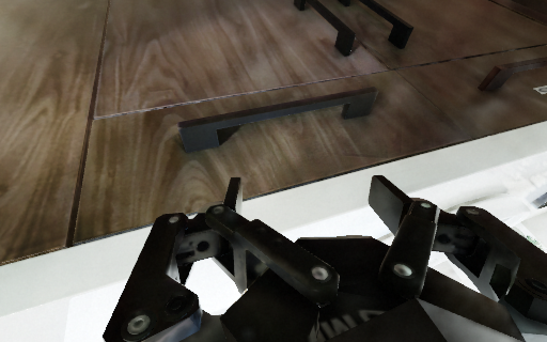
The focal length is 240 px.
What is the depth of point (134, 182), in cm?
22.6
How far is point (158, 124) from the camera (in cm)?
27.4
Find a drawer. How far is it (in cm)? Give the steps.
Location: (328, 118)
Edges: (82, 183), (420, 93)
Size in pixels = sqrt((420 - 82)^2 + (183 - 93)^2) = 350 px
Real size: about 40.4 cm
Distance = focal length * real size / size in pixels = 240 * 40.4 / 350 = 27.7 cm
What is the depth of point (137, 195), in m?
0.218
